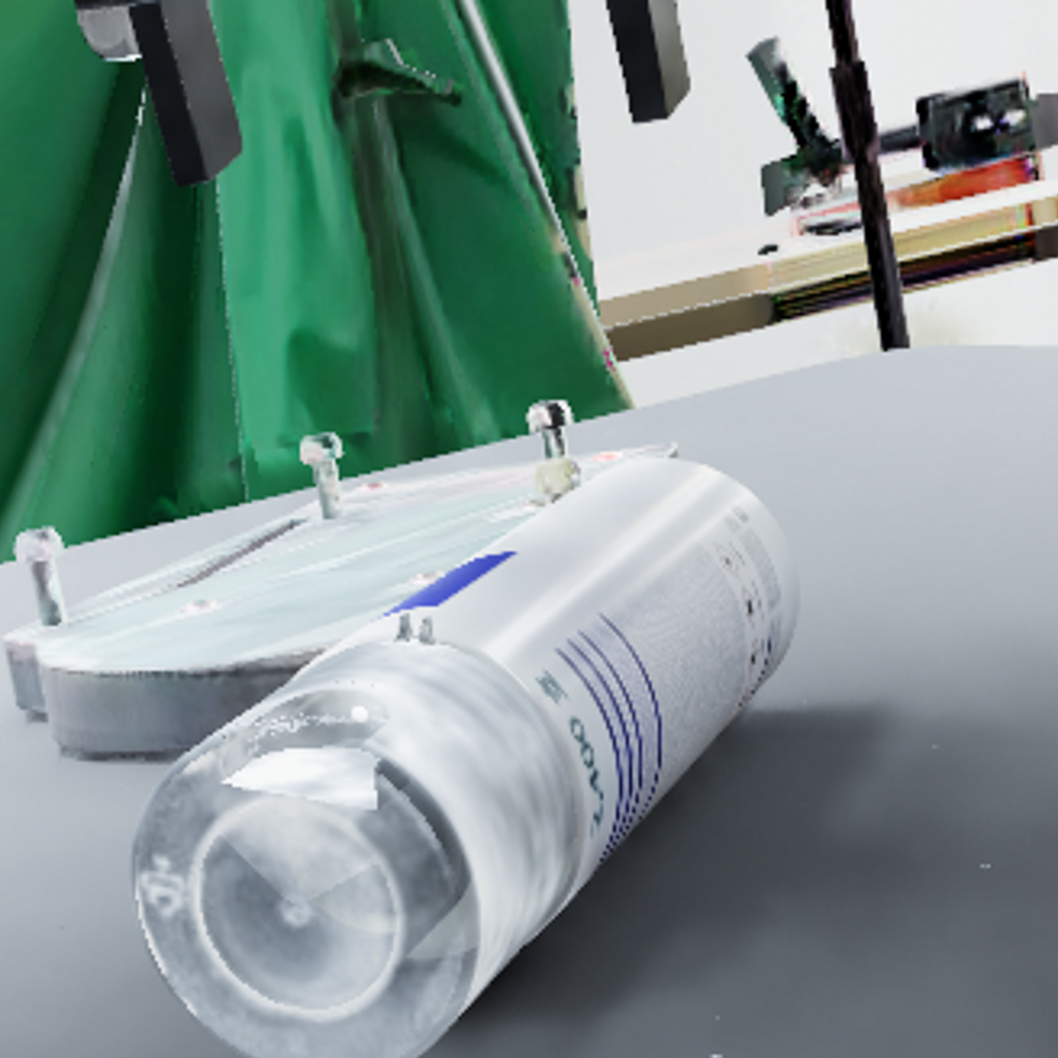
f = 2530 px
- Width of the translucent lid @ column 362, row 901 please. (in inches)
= 2.9
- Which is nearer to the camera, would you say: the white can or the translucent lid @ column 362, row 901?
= translucent lid
